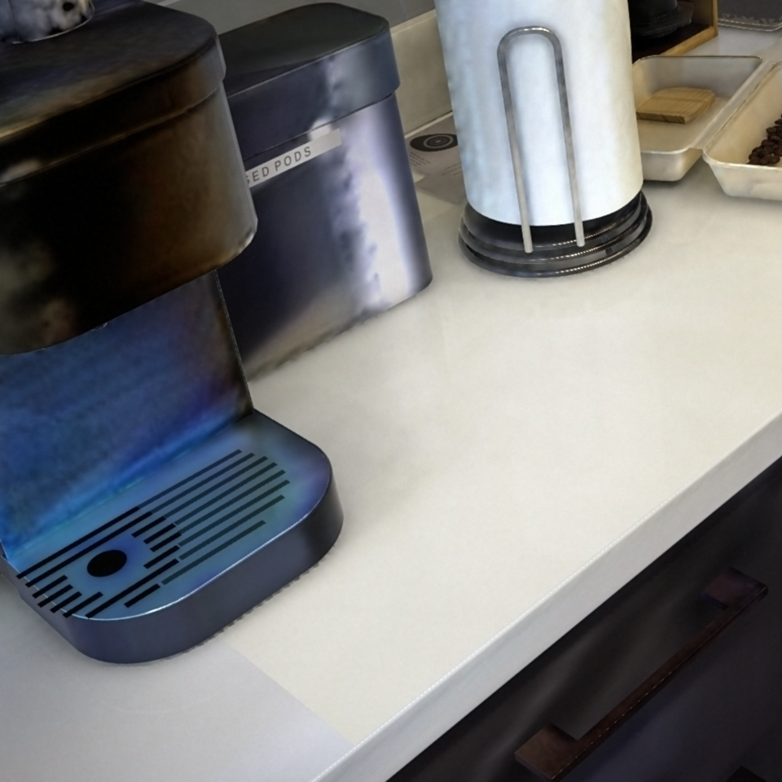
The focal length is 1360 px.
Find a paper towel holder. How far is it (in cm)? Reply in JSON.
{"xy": [541, 235], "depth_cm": 111.5}
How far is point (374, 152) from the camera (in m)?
1.03
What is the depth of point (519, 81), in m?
1.02
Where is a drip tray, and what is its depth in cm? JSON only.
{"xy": [178, 637], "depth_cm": 79.3}
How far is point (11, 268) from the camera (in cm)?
65.8
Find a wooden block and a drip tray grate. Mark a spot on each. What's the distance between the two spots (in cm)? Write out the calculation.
Wooden block: pixel (672, 98), depth ~ 133.7 cm
Drip tray grate: pixel (133, 538), depth ~ 83.4 cm
Difference in the image plane ~ 53.8 cm
Depth difference = 133.7 - 83.4 = 50.3 cm
Total distance = sqrt(difference in the image plane**2 + depth difference**2) = sqrt(53.8**2 + 50.3**2) = 73.7 cm
